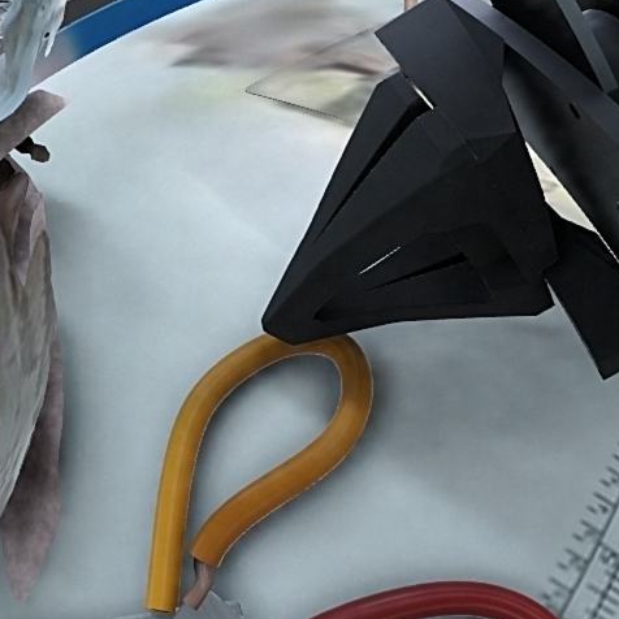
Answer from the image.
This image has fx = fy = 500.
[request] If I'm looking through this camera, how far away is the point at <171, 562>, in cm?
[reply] 11.7
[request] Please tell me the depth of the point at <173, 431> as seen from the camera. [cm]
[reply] 14.0
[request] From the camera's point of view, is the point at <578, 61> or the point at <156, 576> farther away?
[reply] point at <156, 576>
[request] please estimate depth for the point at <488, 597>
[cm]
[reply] 10.1
